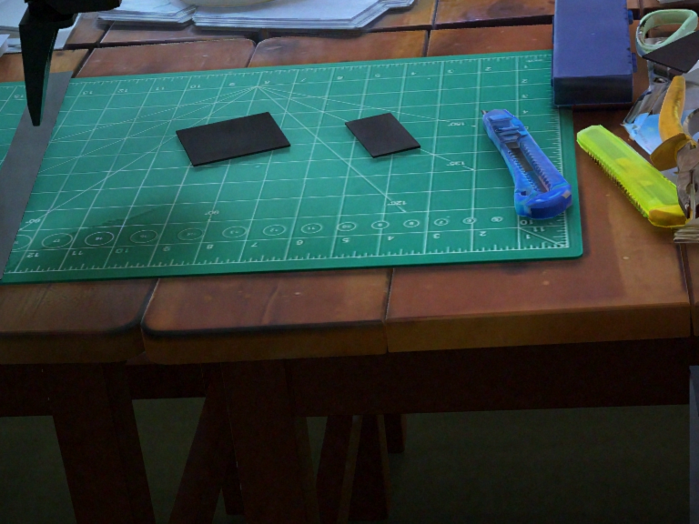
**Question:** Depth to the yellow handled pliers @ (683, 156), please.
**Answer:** Approximately 89.8 cm.

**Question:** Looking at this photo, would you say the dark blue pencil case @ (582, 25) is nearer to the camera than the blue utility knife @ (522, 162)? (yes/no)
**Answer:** No.

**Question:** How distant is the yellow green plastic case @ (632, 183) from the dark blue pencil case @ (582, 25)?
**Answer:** Approximately 22.2 cm.

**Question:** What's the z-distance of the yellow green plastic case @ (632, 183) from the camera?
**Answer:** Approximately 90.5 cm.

